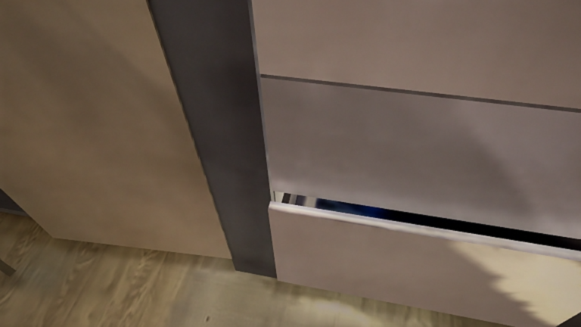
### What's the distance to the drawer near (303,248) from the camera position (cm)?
65.2cm

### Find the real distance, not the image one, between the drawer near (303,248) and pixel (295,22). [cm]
40.6cm

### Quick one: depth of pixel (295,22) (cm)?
36.2cm

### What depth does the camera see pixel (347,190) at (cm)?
55.1cm

